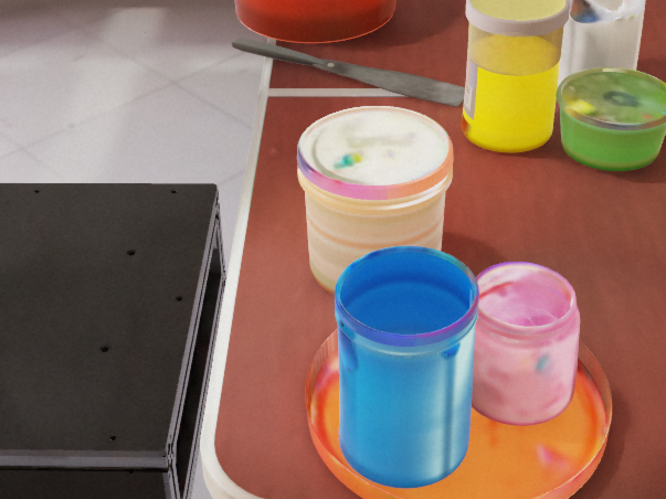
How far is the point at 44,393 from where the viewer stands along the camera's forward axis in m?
1.369

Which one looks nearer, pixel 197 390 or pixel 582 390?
pixel 582 390

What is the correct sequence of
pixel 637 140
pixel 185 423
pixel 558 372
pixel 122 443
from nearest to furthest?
pixel 558 372, pixel 637 140, pixel 122 443, pixel 185 423

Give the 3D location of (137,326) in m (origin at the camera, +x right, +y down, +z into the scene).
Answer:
(-0.239, 0.094, 1.459)

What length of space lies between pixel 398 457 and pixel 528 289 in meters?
0.186

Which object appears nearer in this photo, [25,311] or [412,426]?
[412,426]

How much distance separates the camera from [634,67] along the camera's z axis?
1.321m

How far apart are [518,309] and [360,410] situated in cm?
18.5

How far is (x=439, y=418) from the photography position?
2.748ft

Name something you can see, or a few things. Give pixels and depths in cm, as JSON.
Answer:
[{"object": "yellow paint jar", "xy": [498, 77], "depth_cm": 118.4}, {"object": "orange lid", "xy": [494, 470], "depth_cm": 88.9}, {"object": "blue paint jar", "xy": [409, 368], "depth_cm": 80.3}]

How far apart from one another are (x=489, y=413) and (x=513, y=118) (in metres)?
0.390

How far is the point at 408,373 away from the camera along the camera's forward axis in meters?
0.805

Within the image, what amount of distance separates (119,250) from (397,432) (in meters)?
0.822

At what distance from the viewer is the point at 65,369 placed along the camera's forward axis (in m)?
1.401

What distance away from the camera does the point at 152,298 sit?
1.500 meters

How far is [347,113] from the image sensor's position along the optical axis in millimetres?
1062

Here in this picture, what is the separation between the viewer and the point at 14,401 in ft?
4.463

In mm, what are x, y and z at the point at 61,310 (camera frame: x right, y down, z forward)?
(-339, 76, 1485)
